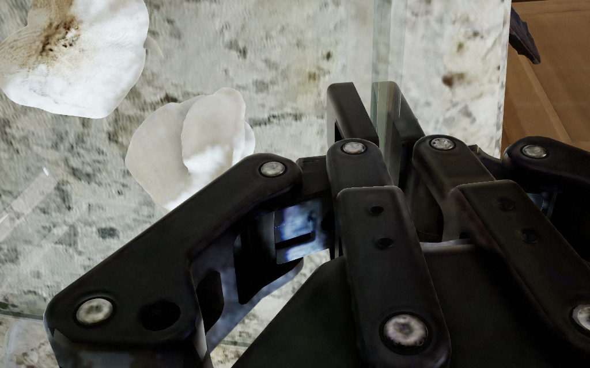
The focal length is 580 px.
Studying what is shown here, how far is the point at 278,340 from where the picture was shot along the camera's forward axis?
8.3cm

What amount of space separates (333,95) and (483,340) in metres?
0.09

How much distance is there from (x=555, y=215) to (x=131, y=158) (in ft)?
0.42

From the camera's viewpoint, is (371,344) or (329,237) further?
(329,237)

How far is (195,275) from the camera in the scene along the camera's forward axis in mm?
99

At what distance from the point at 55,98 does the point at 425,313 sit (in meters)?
0.14

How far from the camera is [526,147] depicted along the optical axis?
0.405ft

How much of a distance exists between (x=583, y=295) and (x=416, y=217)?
0.06 metres

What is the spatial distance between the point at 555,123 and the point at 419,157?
20.84 inches

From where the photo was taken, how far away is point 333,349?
0.265 ft

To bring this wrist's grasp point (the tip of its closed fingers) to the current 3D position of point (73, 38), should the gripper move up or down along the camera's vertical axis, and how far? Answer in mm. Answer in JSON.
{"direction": "up", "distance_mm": 22}

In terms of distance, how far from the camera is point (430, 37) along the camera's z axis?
0.835ft

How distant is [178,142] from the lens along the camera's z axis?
192 mm

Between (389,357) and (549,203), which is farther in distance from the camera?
(549,203)

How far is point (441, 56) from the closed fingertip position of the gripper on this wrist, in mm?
106

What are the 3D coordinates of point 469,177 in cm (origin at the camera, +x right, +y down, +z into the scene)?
(3.5, -0.1, 11.4)

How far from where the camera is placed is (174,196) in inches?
7.24

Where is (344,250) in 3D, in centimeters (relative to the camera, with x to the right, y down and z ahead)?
(0.8, 1.1, 9.3)

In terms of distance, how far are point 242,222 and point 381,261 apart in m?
0.03

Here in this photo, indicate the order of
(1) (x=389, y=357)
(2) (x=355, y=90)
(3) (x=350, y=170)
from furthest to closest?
(2) (x=355, y=90) → (3) (x=350, y=170) → (1) (x=389, y=357)

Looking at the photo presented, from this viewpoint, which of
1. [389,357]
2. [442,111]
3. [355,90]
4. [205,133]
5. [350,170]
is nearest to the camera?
[389,357]

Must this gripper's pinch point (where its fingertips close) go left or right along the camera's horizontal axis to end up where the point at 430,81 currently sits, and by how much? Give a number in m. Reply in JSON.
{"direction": "right", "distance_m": 0.043}

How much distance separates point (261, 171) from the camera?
11.9 centimetres

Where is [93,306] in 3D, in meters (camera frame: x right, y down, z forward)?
(-0.030, 0.018, 0.086)

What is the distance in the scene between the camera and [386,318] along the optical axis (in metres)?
0.08

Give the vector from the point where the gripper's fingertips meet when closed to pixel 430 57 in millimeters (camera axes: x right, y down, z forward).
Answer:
(42, -36, 89)

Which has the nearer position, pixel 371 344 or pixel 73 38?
pixel 371 344
